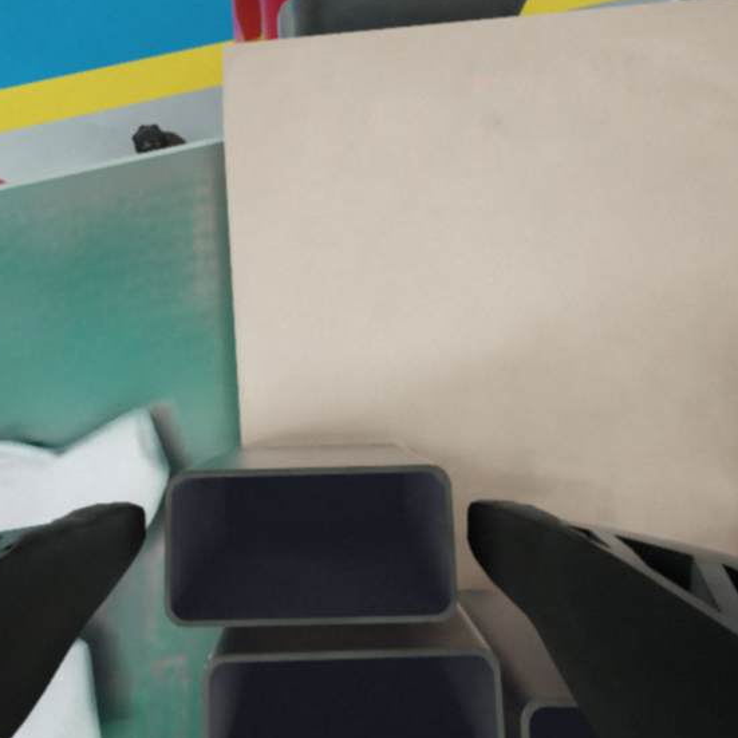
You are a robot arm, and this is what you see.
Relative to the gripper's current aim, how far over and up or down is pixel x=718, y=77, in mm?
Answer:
135 mm to the right, 127 mm up
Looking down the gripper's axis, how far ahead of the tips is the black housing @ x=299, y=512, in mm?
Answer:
37 mm
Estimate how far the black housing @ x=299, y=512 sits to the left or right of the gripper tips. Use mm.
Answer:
4 mm to the left
